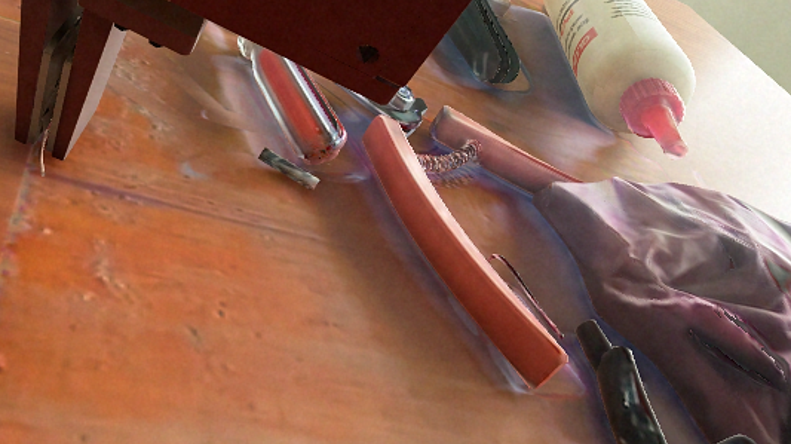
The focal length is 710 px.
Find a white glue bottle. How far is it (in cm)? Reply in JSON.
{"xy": [622, 51], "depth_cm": 39.6}
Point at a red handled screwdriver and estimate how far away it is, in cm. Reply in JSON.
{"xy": [288, 85], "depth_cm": 25.4}
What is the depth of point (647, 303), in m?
0.250
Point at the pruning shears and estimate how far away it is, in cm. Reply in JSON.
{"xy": [391, 119], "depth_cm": 27.4}
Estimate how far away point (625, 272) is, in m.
0.261
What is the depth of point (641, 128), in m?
0.386
